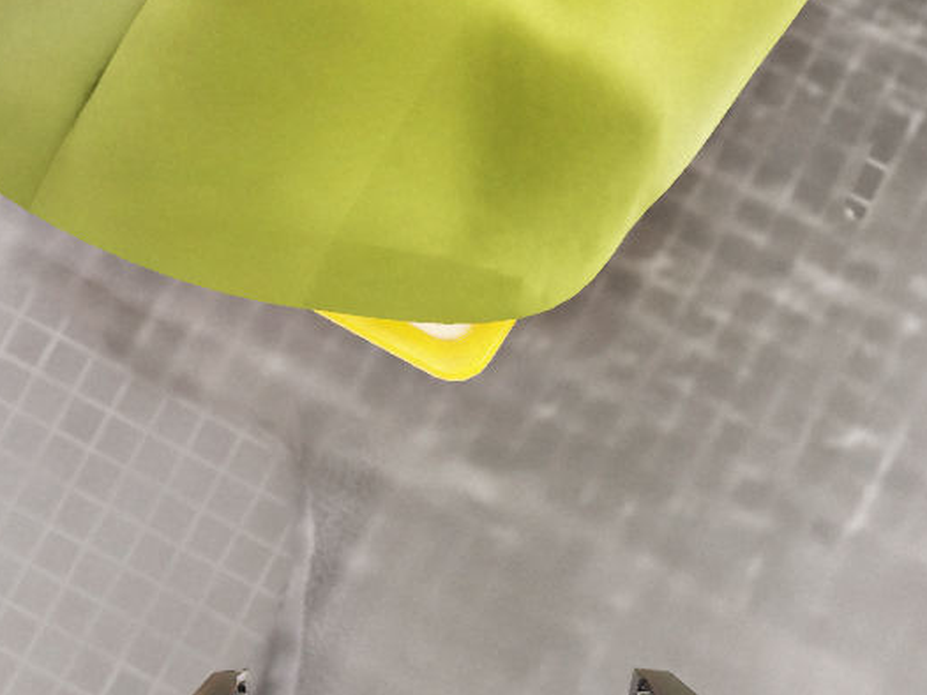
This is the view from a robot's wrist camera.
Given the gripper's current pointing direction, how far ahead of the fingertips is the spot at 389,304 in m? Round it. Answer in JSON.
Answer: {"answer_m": 0.08}
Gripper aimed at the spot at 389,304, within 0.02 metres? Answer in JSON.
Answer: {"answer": true}
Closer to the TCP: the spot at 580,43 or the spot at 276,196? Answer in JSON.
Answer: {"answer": "spot at 276,196"}
